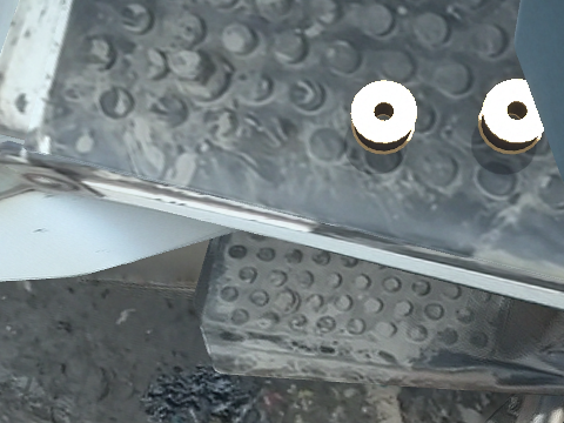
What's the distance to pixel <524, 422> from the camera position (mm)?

1233

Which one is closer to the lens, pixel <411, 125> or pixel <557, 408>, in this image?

pixel <411, 125>

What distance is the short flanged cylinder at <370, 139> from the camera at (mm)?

367

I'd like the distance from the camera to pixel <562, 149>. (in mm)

190

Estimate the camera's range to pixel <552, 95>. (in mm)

183

